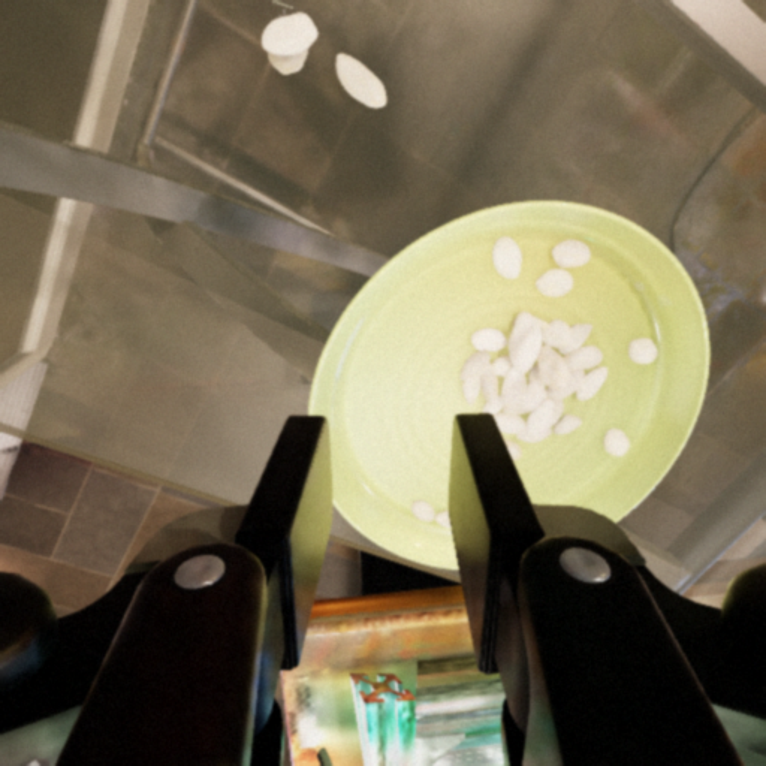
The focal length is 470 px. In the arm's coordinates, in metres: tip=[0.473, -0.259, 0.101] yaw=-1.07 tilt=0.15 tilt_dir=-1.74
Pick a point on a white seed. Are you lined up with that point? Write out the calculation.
White seed: at (295, 33)
Where the gripper would land: (355, 307)
Gap right in the image ≈ -0.017 m
Gap up in the image ≈ 0.091 m
Image right, in the arm's axes = (cos(yaw), sin(yaw)) = (cos(-1.07), sin(-1.07)) = (0.480, -0.877)
Image up, in the arm's axes = (-sin(yaw), cos(yaw)) = (0.877, 0.480)
Move = gap right * image right + gap up * image up = -0.017 * (0.480, -0.877) + 0.091 * (0.877, 0.480) = (0.072, 0.059) m
Goal = tip + move = (0.473, -0.259) + (0.072, 0.059) = (0.545, -0.200) m
Distance to move = sqrt(0.072^2 + 0.059^2) = 0.093 m
Lined up (within 0.02 m)? 0.093 >= 0.02, so no
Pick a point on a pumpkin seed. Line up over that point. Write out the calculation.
Pumpkin seed: at (509, 400)
Where the gripper would land: (355, 307)
Gap right in the image ≈ 0.073 m
Gap up in the image ≈ -0.050 m
Image right, in the arm's axes = (cos(yaw), sin(yaw)) = (cos(-1.07), sin(-1.07)) = (0.480, -0.877)
Image up, in the arm's axes = (-sin(yaw), cos(yaw)) = (0.877, 0.480)
Move = gap right * image right + gap up * image up = 0.073 * (0.480, -0.877) + (-0.050) * (0.877, 0.480) = (-0.009, -0.088) m
Goal = tip + move = (0.473, -0.259) + (-0.009, -0.088) = (0.464, -0.347) m
Distance to move = sqrt((-0.009)^2 + (-0.088)^2) = 0.088 m
Lined up to begin with (within 0.02 m)? 0.088 >= 0.02, so no
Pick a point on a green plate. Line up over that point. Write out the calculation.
Green plate: at (388, 344)
Where the gripper would land: (355, 307)
Gap right in the image ≈ 0.015 m
Gap up in the image ≈ -0.022 m
Image right, in the arm's axes = (cos(yaw), sin(yaw)) = (cos(-1.07), sin(-1.07)) = (0.480, -0.877)
Image up, in the arm's axes = (-sin(yaw), cos(yaw)) = (0.877, 0.480)
Move = gap right * image right + gap up * image up = 0.015 * (0.480, -0.877) + (-0.022) * (0.877, 0.480) = (-0.012, -0.024) m
Goal = tip + move = (0.473, -0.259) + (-0.012, -0.024) = (0.461, -0.283) m
Distance to move = sqrt((-0.012)^2 + (-0.024)^2) = 0.027 m
Lined up to begin with (within 0.02 m)? 0.027 >= 0.02, so no
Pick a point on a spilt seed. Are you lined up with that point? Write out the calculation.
Spilt seed: at (356, 71)
Where the gripper would land: (355, 307)
Gap right in the image ≈ 0.003 m
Gap up in the image ≈ 0.081 m
Image right, in the arm's axes = (cos(yaw), sin(yaw)) = (cos(-1.07), sin(-1.07)) = (0.480, -0.877)
Image up, in the arm's axes = (-sin(yaw), cos(yaw)) = (0.877, 0.480)
Move = gap right * image right + gap up * image up = 0.003 * (0.480, -0.877) + 0.081 * (0.877, 0.480) = (0.072, 0.036) m
Goal = tip + move = (0.473, -0.259) + (0.072, 0.036) = (0.545, -0.223) m
Distance to move = sqrt(0.072^2 + 0.036^2) = 0.080 m
Lined up (within 0.02 m)? 0.080 >= 0.02, so no
